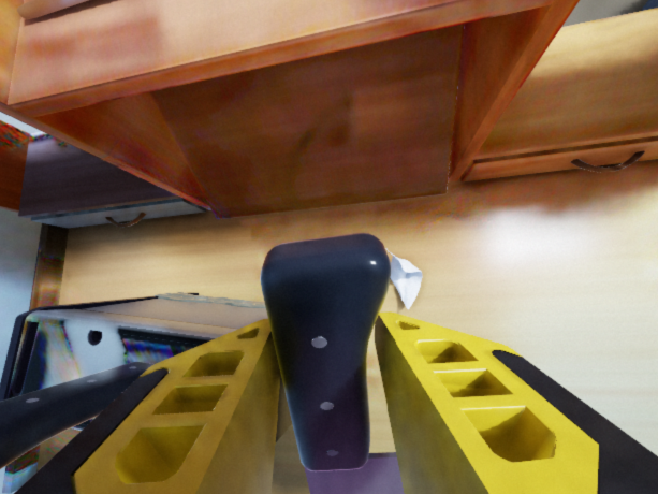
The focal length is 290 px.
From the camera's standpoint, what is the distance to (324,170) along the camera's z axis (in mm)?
375

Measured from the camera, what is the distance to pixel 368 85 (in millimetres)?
306

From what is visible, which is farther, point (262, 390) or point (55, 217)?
point (55, 217)

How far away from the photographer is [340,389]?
0.086 metres

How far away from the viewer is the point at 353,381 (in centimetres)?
8.4

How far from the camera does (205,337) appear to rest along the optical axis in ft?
0.632

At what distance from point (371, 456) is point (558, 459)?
102 millimetres

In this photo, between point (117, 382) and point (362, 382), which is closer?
point (362, 382)

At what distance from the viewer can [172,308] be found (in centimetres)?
29.3

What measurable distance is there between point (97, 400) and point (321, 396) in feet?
0.421

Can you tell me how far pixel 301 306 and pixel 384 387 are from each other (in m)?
0.042

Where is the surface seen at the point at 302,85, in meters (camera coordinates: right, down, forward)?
(-0.029, -0.175, 0.310)

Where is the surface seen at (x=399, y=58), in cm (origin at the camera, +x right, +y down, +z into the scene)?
(7.1, -18.9, 28.8)

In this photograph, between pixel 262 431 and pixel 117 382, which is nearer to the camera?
pixel 262 431

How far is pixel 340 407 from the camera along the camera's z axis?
9.0 cm

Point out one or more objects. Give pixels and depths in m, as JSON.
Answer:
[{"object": "black handled knife", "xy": [331, 398], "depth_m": 0.088}, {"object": "white paper tissue", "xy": [412, 277], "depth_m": 0.373}, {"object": "wooden drawer", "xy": [499, 164], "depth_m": 0.338}]

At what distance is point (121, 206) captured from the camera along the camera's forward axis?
41.4 centimetres
